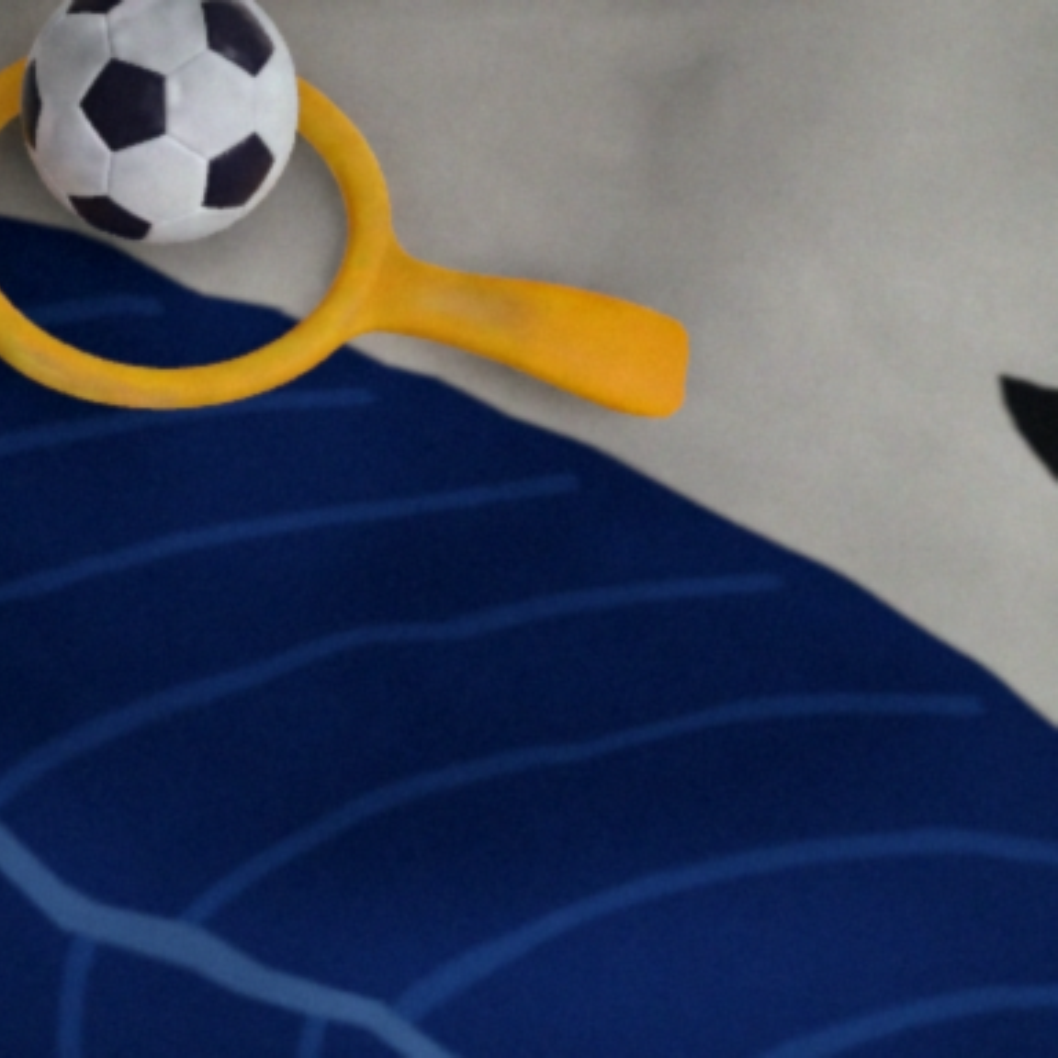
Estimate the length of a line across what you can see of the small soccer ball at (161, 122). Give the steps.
Actual span: about 3.5 cm
Edges: (22, 122), (296, 122)
Span in the image = 296 - 22 = 274 px
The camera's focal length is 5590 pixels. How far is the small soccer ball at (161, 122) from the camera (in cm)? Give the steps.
Distance from the camera = focal length * actual span / span in the image = 5590 * 3.5 / 274 = 71.4 cm
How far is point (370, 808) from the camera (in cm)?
67.5
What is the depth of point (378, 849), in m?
0.67
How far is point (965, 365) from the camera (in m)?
0.72
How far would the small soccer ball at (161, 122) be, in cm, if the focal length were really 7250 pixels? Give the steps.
Distance from the camera = focal length * actual span / span in the image = 7250 * 3.5 / 274 = 92.6 cm
